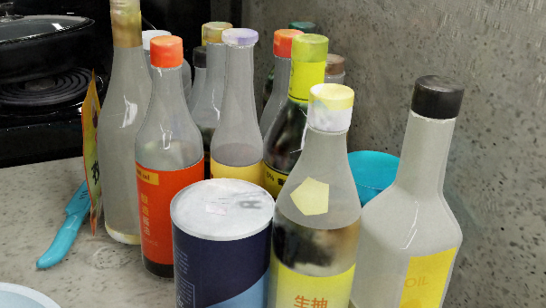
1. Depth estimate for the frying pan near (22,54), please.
755 mm
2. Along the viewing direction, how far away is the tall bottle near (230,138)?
457 mm
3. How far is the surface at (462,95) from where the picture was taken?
327 mm
